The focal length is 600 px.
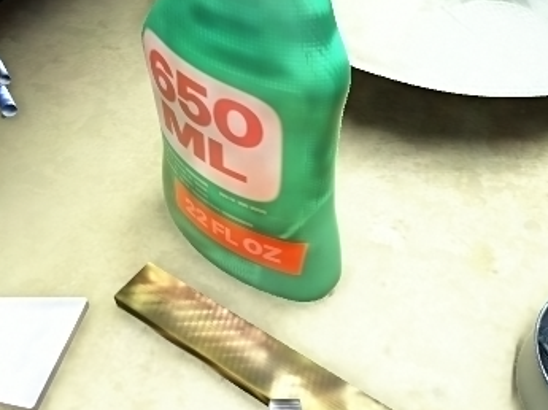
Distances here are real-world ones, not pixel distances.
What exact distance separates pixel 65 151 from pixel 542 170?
30.5 cm

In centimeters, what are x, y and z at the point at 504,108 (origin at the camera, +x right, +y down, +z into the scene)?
(16.2, -6.7, 41.7)

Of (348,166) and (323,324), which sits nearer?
(323,324)

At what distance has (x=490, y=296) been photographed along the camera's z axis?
1.023 ft

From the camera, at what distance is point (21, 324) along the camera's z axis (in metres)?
0.294

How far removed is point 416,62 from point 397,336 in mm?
154

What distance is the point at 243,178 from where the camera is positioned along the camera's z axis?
26.3cm

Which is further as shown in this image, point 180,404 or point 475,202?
point 475,202

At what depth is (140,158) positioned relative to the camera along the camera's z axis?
1.260 feet

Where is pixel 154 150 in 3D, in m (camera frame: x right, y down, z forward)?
(-0.077, -0.035, 0.389)

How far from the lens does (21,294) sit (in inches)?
12.37

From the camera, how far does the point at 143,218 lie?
1.146 feet

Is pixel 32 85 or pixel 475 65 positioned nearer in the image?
pixel 475 65

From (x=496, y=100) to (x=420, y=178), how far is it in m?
0.103

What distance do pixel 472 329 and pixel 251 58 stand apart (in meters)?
0.178

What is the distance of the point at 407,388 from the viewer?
0.910 feet

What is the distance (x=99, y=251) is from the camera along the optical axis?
1.092ft
